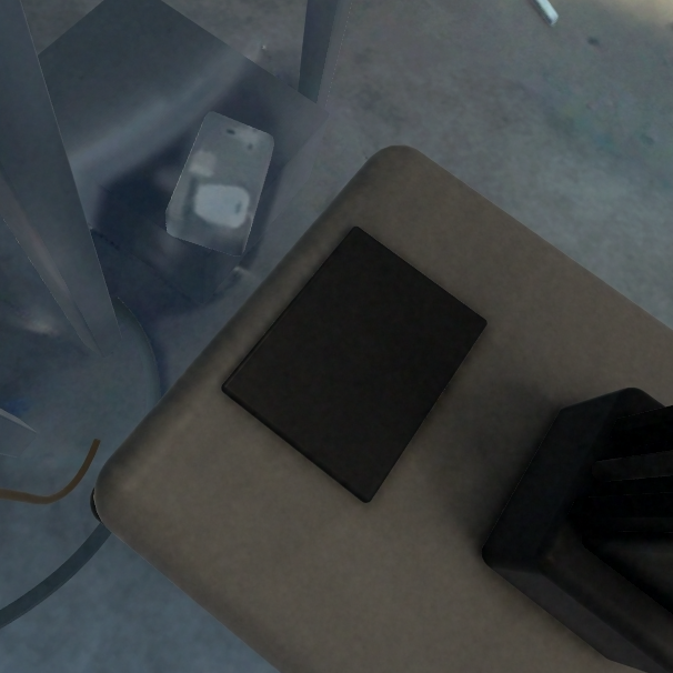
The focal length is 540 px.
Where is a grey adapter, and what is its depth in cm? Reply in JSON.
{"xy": [233, 173], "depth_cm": 52.4}
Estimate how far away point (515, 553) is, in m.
0.375
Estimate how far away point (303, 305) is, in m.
0.459
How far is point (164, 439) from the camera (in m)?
0.421
